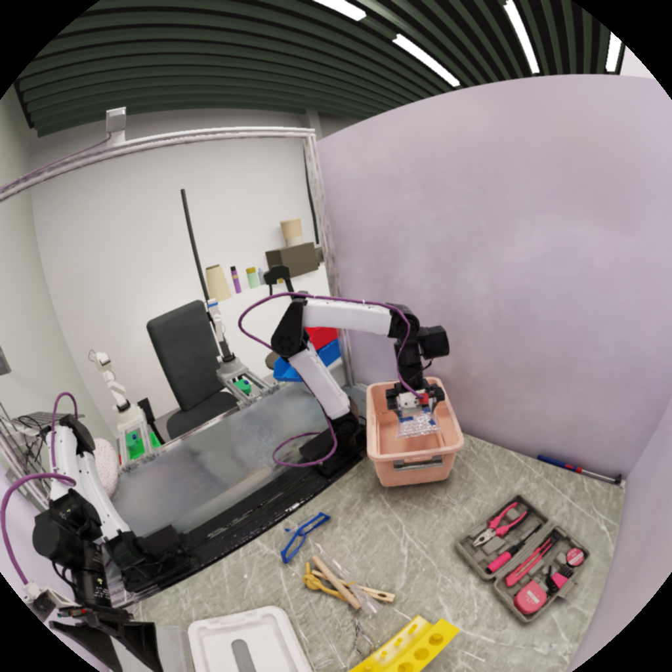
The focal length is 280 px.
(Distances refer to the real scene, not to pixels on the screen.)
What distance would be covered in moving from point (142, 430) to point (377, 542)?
98.5cm

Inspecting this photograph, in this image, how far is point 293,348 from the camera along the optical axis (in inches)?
22.80

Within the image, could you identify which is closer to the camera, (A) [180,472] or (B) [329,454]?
(B) [329,454]

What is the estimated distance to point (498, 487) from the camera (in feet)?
1.751

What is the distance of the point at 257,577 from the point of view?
426mm

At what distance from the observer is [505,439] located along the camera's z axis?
67.3 cm

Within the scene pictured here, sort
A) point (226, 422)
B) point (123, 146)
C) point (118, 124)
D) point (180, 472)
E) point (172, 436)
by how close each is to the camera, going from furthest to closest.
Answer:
point (172, 436) → point (226, 422) → point (180, 472) → point (123, 146) → point (118, 124)

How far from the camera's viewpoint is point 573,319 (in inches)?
17.33

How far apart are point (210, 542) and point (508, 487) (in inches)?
28.68

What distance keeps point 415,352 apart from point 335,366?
1.510ft

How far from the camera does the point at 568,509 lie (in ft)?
1.317

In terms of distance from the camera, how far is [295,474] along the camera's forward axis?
2.303ft

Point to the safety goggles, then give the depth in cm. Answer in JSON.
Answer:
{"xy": [302, 524], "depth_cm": 51.4}

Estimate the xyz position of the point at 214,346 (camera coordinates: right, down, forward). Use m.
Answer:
(-0.767, 0.068, 1.671)

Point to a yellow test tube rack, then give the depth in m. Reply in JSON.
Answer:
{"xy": [427, 641], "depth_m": 0.218}

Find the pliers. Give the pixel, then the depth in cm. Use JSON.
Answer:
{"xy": [503, 529], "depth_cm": 41.3}

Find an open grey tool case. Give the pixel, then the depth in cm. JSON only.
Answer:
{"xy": [463, 541], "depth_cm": 43.0}

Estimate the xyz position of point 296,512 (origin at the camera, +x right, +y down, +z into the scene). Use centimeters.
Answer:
(-9.6, 42.7, 59.0)

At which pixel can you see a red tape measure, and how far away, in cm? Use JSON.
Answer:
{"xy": [528, 590], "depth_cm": 26.9}

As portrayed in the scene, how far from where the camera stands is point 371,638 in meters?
0.287

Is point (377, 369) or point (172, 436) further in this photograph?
point (172, 436)

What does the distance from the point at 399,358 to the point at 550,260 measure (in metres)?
0.395
